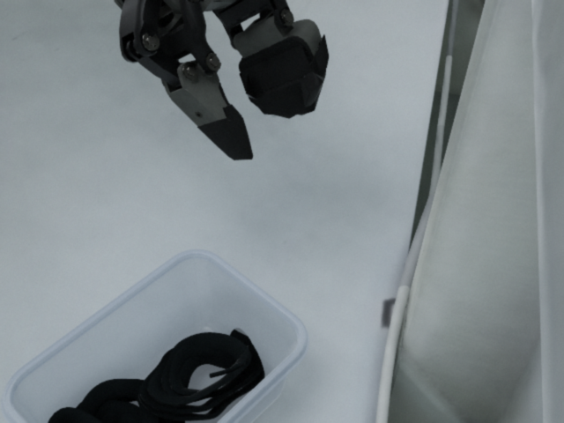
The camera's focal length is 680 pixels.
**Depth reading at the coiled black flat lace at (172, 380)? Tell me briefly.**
It's 0.369 meters away.

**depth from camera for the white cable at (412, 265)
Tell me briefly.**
Roughly 0.459 meters from the viewpoint.

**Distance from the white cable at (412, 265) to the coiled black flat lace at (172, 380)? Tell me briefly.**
Around 0.181 meters, point to point.

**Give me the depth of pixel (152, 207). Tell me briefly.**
The depth is 0.504 meters.

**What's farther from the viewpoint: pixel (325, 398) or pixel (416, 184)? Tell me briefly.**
Pixel (416, 184) is deeper.

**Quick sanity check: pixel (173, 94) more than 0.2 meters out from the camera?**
Yes.

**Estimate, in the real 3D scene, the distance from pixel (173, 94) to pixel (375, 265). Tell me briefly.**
About 0.198 meters, straight-line.

